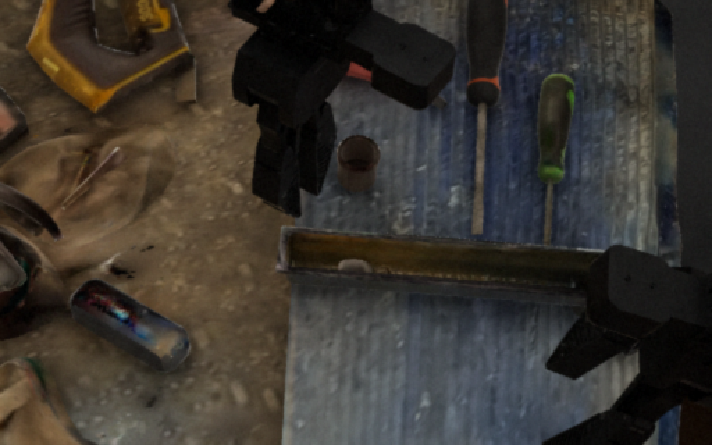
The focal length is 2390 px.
How far back from the lens is the long narrow channel at (398, 274)? Roughly is fine. Use a full sentence. -> The distance between the camera and the long narrow channel at (398, 274) comes out to 189 cm.
I'm trying to tell which is farther from the camera, the spot at pixel (257, 59) or the spot at pixel (488, 86). Use a full sentence. -> Between the spot at pixel (257, 59) and the spot at pixel (488, 86), the one lying at greater depth is the spot at pixel (488, 86).
How far is the socket at (355, 178) from me, looking through this camera? Roughly is fine. Use a full sentence. -> The range from the camera to the socket at (355, 178) is 195 cm.
How far away does the spot at pixel (118, 139) sit from the point where this was shot? Roughly is fine. Use a full sentence. -> The estimated depth of the spot at pixel (118, 139) from the camera is 207 cm.
Estimate the distance between the camera and the spot at pixel (31, 219). Roughly is fine. Use a full sentence. -> Measured from the camera, the spot at pixel (31, 219) is 200 cm away.
I want to know how far the spot at pixel (257, 59) is from the socket at (355, 178). Roughly is fine. Use a full sentence. -> In the real scene, the spot at pixel (257, 59) and the socket at (355, 178) are separated by 24 cm, point to point.
How far from the camera would you say the spot at pixel (50, 75) is? Roughly is fine. Use a full sentence. -> The picture puts the spot at pixel (50, 75) at a depth of 208 cm.
So how far away from us is the spot at pixel (164, 52) in this picture? Roughly is fine. Use a full sentence. -> From the viewpoint of this photo, the spot at pixel (164, 52) is 209 cm away.
